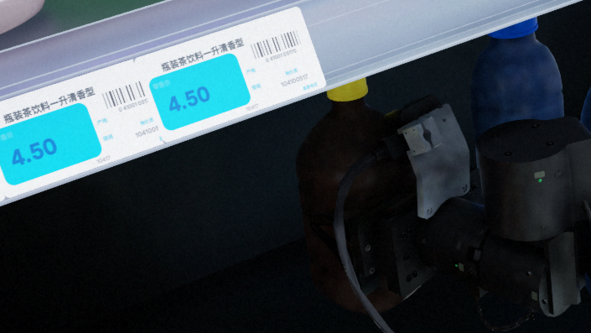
The surface at (119, 314) sits deeper in the scene than the surface at (569, 326), by 13.5 centimeters.
Along the camera's viewing axis, the surface at (510, 102) is 71.1 centimeters out.
As for the surface at (340, 132) and the surface at (299, 252), the farther away is the surface at (299, 252).
Between the surface at (504, 91) and the surface at (479, 148), the one lying at greater depth is the surface at (504, 91).
